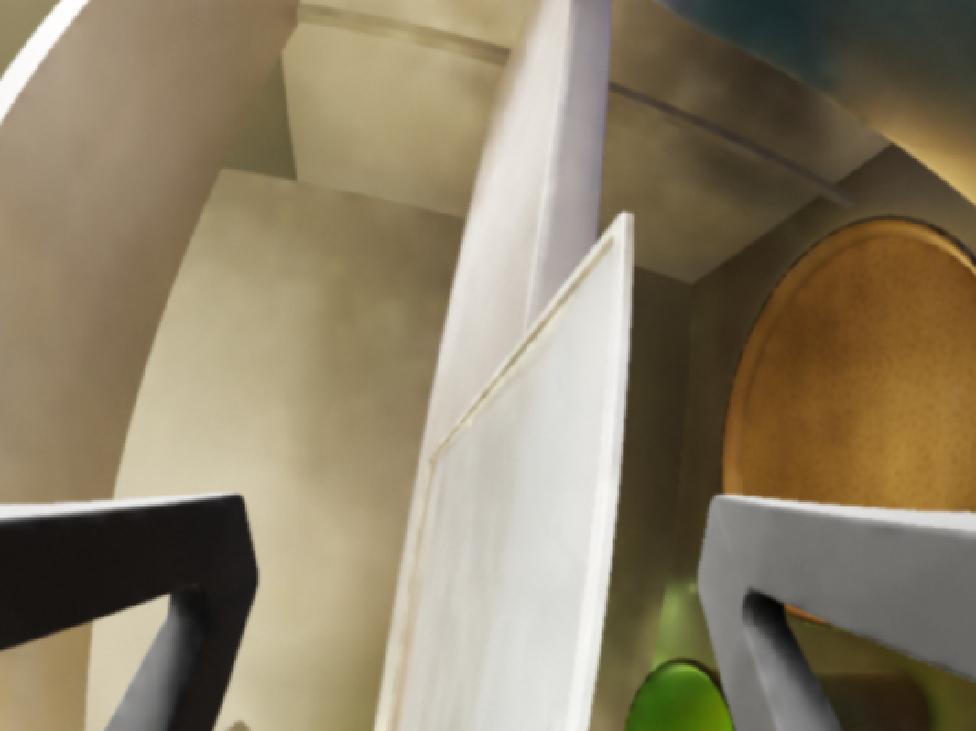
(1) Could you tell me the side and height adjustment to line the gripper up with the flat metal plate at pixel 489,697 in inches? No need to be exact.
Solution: Right by 0 inches, down by 5 inches.
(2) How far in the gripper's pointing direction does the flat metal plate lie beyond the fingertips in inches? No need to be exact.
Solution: 4 inches.
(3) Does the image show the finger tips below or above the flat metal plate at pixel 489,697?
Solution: Above.
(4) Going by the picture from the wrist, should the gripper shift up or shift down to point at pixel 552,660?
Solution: Down.
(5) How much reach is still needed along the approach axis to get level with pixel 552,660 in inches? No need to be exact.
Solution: 3 inches.
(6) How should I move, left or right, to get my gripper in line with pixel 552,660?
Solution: Right.
